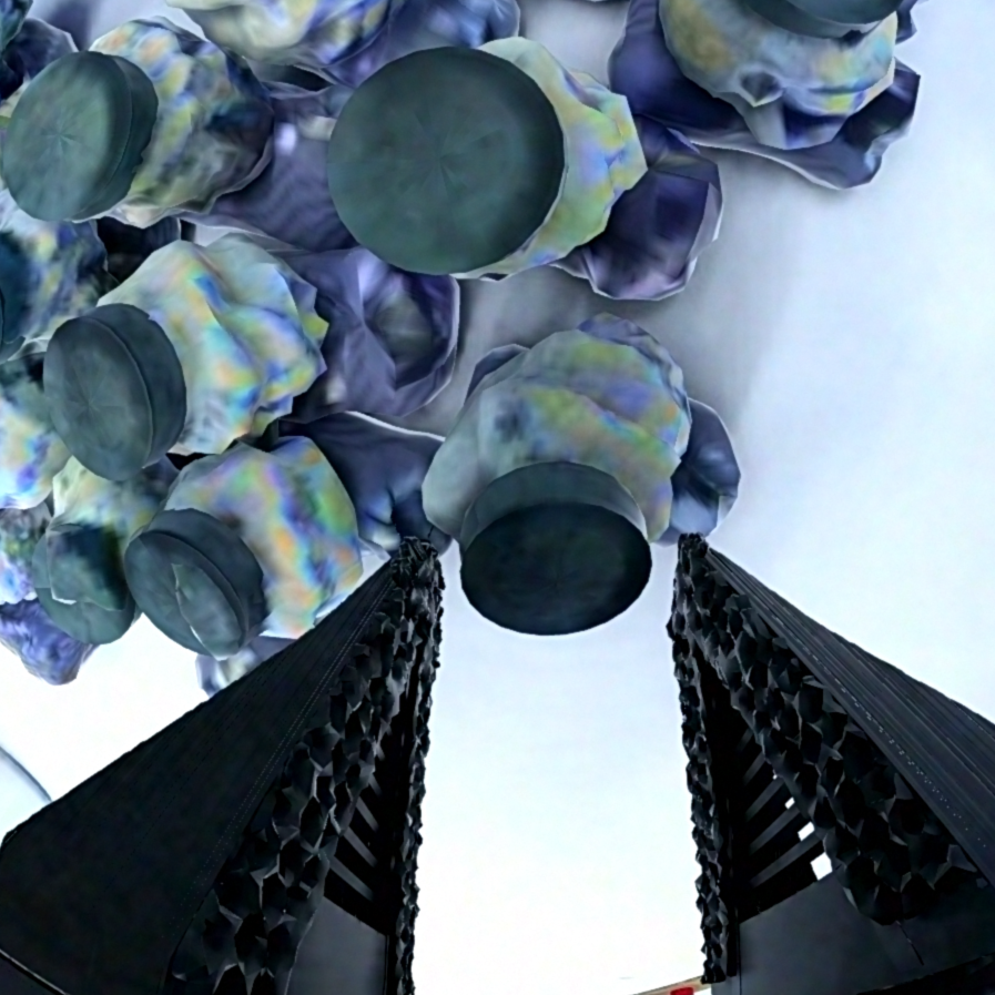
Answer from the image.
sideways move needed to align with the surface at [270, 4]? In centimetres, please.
It comes to 4.6 cm to the left.

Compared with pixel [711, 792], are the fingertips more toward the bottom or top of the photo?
The fingertips are nearer the top of the photo than pixel [711, 792].

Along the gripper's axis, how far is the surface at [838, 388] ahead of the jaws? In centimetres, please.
5.3 cm or so.

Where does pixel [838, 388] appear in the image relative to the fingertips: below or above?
Pixel [838, 388] appears above the fingertips in the image.

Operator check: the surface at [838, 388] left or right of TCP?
Easy: right.

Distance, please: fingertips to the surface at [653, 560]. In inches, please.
2.7 in away.

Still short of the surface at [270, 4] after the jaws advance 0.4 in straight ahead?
Yep

